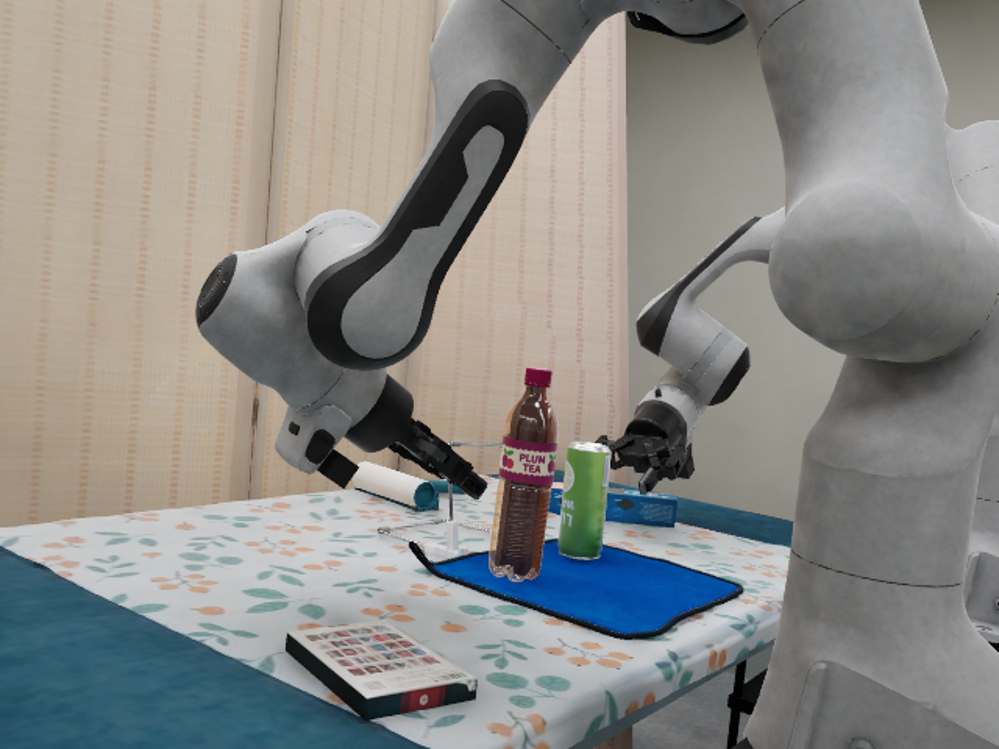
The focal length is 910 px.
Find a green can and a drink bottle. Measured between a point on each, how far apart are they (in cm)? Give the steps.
Green can: pixel (592, 481), depth ≈ 114.8 cm
Drink bottle: pixel (520, 484), depth ≈ 102.0 cm
Difference across the image ≈ 9.4 cm
Depth difference = 114.8 − 102.0 = 12.8 cm
Distance = √(difference across the image² + depth difference²) = √(9.4² + 12.8²) = 15.9 cm
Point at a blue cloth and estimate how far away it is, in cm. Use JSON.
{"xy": [628, 599], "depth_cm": 101.1}
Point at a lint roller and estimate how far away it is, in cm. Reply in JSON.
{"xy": [415, 487], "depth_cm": 135.6}
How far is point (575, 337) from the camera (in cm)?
190.0
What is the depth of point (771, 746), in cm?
60.3
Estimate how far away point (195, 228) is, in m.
1.432
